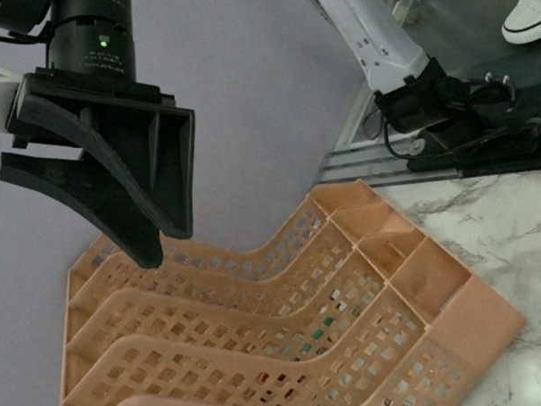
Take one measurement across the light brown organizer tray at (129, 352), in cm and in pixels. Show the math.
Physical size ≈ 46.0 cm
Edges: (67, 295), (500, 295)
Size in pixels = 500 - 67 = 433 px
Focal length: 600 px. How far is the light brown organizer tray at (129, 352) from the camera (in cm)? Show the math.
Distance = focal length × physical size / size in pixels = 600 × 46.0 / 433 = 63.7 cm
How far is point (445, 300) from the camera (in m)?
0.634
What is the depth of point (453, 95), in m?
0.682
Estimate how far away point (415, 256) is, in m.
0.605
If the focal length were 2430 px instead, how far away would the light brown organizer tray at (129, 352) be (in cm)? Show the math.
Distance = focal length × physical size / size in pixels = 2430 × 46.0 / 433 = 258.2 cm
